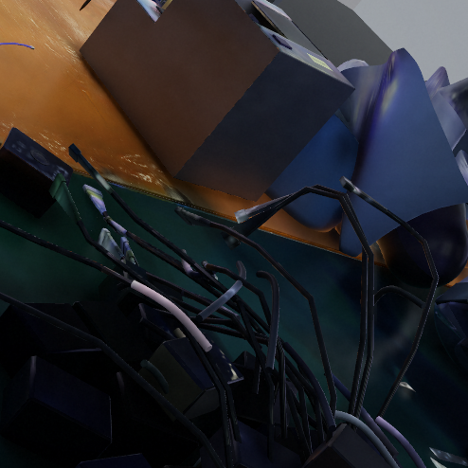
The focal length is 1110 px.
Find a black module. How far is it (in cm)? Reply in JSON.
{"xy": [33, 409], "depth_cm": 55.2}
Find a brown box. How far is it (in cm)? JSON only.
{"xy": [209, 89], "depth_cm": 97.3}
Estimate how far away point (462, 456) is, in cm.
96.1
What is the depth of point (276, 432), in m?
0.692
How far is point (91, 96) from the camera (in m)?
1.015
